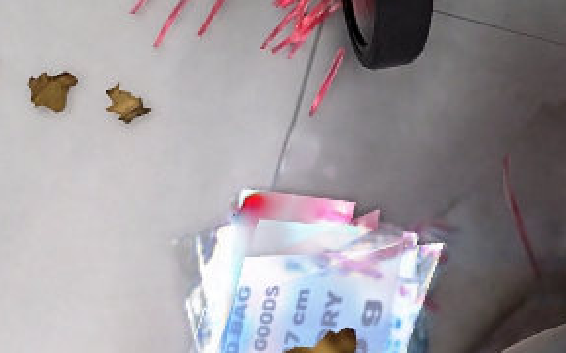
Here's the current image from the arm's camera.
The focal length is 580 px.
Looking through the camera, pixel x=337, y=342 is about 7.4 inches away.
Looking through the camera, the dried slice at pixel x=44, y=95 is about 24.3 inches away.
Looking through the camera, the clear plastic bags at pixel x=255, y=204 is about 23.4 inches away.
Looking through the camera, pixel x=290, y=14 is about 25.1 inches away.
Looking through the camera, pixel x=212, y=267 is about 23.2 inches away.
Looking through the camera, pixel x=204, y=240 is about 23.4 inches away.
